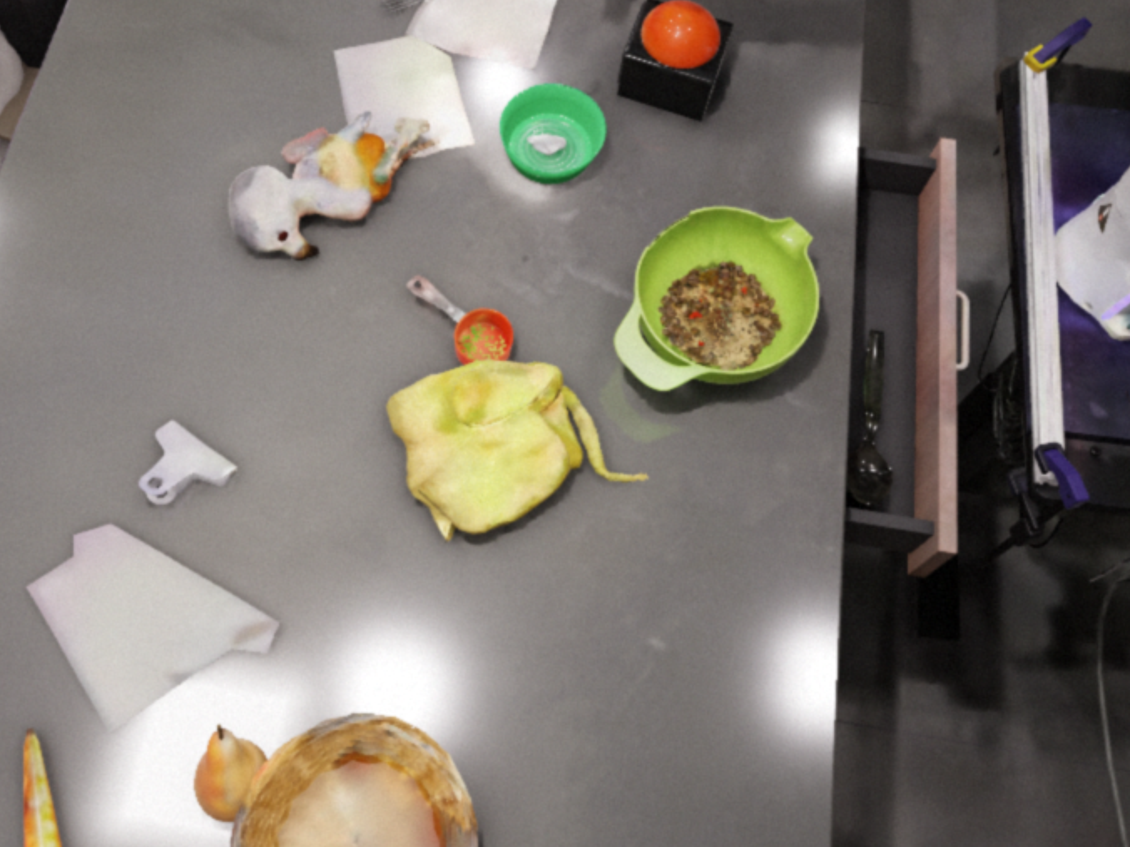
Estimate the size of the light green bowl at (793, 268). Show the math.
Actual size ≈ 19.5 cm
Edge pixels: (632, 304), (818, 285)
Apparent size = √((818 - 632)² + (304 - 285)²) = 187 px
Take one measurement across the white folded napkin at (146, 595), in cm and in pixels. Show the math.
Actual size ≈ 17.0 cm
Edge pixels: (106, 524), (192, 674)
Apparent size = √((192 - 106)² + (674 - 524)²) = 173 px
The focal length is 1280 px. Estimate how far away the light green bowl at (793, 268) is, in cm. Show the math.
Depth = focal length · actual size / apparent size = 1280 · 19.5 / 187 = 133.5 cm
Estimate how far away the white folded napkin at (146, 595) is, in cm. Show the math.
Depth = focal length · actual size / apparent size = 1280 · 17.0 / 173 = 125.8 cm
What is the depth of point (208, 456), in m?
1.271
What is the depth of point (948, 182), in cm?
151.9
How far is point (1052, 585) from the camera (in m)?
2.170
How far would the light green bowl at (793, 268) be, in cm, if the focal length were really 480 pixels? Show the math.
Depth = focal length · actual size / apparent size = 480 · 19.5 / 187 = 50.1 cm
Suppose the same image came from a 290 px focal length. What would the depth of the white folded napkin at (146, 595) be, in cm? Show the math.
Depth = focal length · actual size / apparent size = 290 · 17.0 / 173 = 28.5 cm
